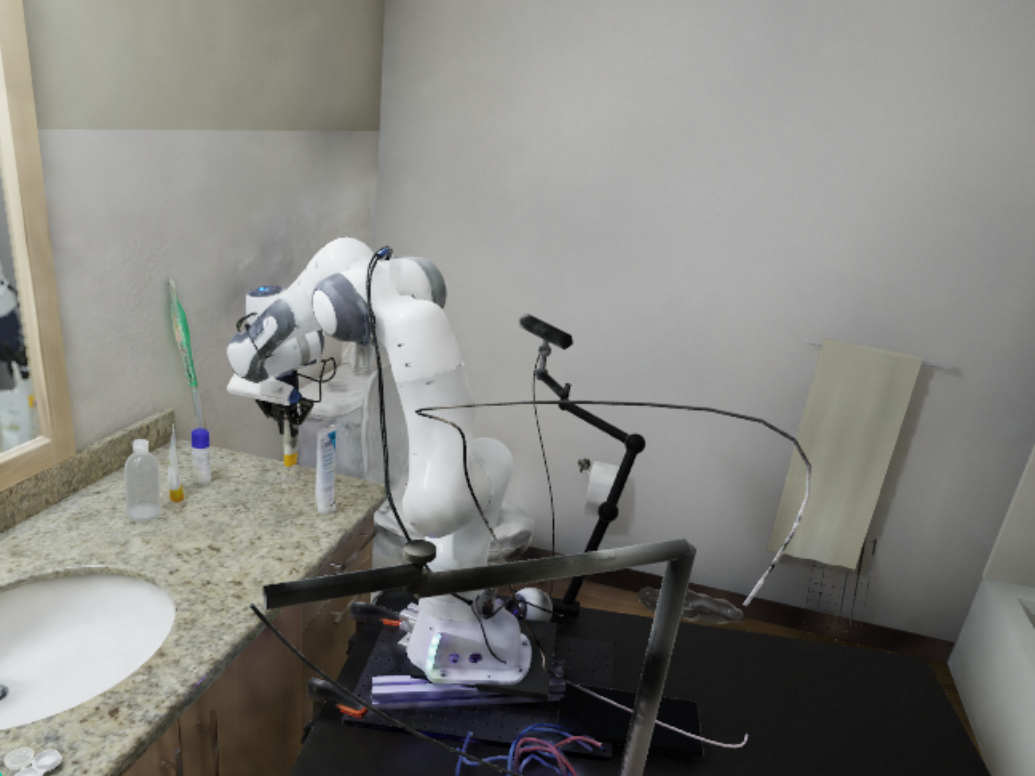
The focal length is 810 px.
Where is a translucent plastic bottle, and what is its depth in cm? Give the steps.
Pixel: (142, 471)
Opposite edges: (142, 455), (142, 522)
Size in pixels = 522 − 455 = 67 px
True size ≈ 13.7 cm
Depth = focal length × true size / size in pixels = 810 × 13.7 / 67 = 165.6 cm
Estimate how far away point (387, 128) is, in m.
2.714
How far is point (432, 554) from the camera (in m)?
0.833
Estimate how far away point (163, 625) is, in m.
1.426
